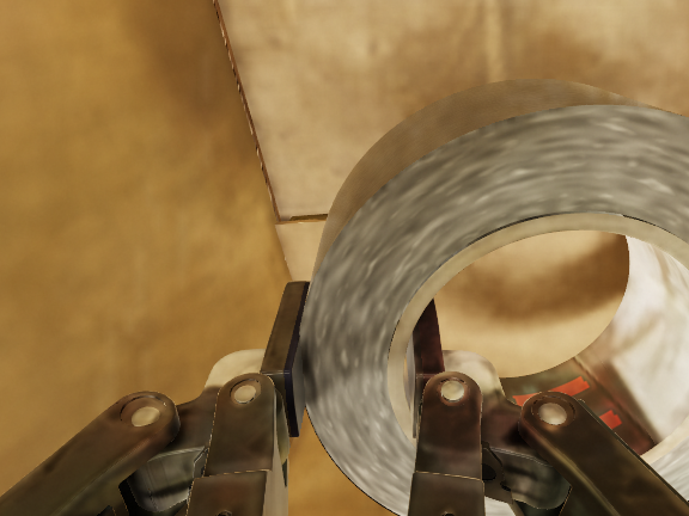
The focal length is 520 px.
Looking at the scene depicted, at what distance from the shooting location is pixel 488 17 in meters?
0.17

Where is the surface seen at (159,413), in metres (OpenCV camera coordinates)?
(-0.035, 0.030, 0.102)

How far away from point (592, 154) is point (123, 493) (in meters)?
0.12

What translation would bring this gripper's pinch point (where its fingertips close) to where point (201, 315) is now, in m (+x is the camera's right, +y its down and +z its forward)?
(-0.055, 0.006, 0.042)

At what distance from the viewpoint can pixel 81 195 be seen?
143 millimetres

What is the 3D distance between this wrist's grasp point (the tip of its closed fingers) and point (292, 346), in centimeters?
3.4

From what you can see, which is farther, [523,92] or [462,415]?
[523,92]

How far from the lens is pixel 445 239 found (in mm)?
110

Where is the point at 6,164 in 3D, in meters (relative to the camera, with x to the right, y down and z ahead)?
(-0.076, -0.021, 0.124)

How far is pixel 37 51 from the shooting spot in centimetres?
13.2

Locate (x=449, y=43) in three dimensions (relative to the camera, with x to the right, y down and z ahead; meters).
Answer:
(0.038, -0.077, 0.183)

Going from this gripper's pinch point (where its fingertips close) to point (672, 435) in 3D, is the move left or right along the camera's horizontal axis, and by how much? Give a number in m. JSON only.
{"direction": "right", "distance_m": 0.080}

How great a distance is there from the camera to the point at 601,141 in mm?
99

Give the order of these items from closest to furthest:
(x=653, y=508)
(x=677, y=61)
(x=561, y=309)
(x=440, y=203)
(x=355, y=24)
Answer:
1. (x=653, y=508)
2. (x=440, y=203)
3. (x=677, y=61)
4. (x=355, y=24)
5. (x=561, y=309)

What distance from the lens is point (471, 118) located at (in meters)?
0.11

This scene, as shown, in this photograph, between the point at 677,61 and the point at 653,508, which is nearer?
the point at 653,508

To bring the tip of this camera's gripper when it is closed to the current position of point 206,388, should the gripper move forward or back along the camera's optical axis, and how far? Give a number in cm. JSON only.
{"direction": "back", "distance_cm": 3.4}

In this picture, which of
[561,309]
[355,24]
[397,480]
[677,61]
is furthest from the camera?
[561,309]

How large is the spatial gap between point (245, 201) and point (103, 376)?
9.3 centimetres

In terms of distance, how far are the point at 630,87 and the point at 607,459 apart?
0.14 m

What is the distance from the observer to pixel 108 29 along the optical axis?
15.2 centimetres

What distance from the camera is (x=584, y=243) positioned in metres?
0.20

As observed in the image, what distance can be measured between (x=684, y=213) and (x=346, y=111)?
0.14 meters

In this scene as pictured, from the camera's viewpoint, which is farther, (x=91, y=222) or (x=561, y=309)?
(x=561, y=309)

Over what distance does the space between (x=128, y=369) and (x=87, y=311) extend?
23mm

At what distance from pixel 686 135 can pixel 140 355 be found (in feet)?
0.50

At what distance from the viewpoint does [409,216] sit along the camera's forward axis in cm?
10.9
